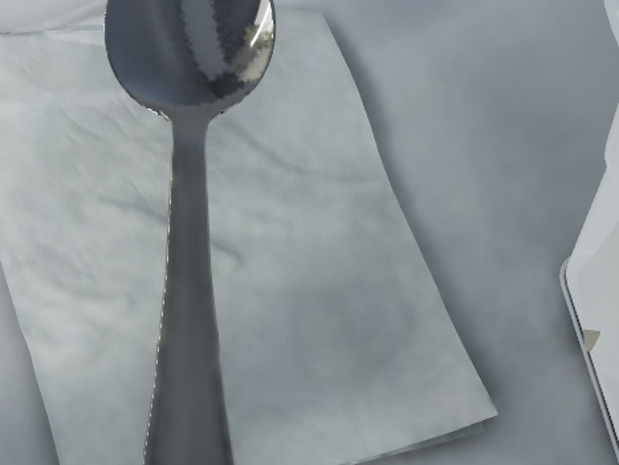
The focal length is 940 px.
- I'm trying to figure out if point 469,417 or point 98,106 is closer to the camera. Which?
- It looks like point 469,417 is nearer.
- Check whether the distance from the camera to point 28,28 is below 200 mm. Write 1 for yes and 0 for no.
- 0
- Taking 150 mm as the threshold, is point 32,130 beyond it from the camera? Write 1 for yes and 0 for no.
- 1
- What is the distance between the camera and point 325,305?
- It's 292 mm away.
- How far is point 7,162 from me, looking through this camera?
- 303 mm, roughly.
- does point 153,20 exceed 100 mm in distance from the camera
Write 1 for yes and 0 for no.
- 1
